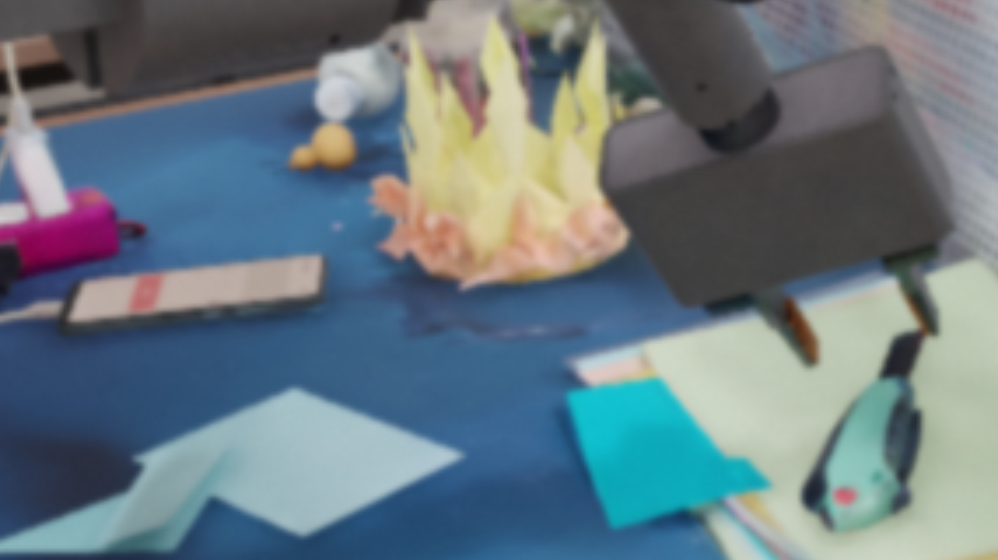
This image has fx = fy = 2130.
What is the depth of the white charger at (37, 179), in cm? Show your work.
Real size ≈ 5.3 cm
Opposite edges: (26, 137), (48, 216)
Size in pixels = √((48 − 26)² + (216 − 137)²) = 82 px
Distance from the camera = focal length × real size / size in pixels = 2130 × 5.3 / 82 = 137.7 cm
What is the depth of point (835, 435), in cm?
104.3
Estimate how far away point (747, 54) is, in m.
0.88
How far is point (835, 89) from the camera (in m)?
0.91
